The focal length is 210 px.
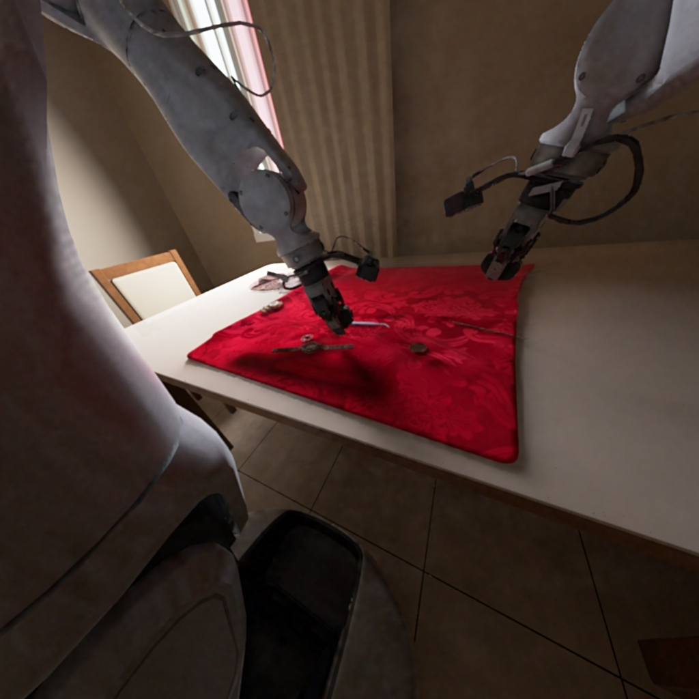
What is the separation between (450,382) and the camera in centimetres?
35.7

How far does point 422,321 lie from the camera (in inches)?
20.82

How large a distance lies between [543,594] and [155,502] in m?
1.069

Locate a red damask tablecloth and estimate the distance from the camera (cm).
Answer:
(466, 396), 33.0 cm

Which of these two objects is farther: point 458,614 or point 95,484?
point 458,614

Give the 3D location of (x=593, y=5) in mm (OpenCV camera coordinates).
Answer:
(737, -1038, 648)

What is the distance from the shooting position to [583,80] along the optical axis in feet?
0.698

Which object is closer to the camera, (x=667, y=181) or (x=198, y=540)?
(x=198, y=540)

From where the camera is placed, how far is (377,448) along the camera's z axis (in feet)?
0.980

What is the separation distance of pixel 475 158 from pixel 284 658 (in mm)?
1716

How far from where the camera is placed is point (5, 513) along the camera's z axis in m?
0.089

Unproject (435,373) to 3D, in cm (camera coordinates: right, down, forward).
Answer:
(15.2, 4.2, 37.9)

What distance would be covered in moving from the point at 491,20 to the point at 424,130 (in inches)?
12.04

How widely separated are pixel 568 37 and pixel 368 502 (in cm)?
177.6

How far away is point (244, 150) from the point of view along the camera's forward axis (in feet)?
0.943

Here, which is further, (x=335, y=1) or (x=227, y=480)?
(x=335, y=1)

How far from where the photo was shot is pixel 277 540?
63.4 cm

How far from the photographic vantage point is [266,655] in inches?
18.47
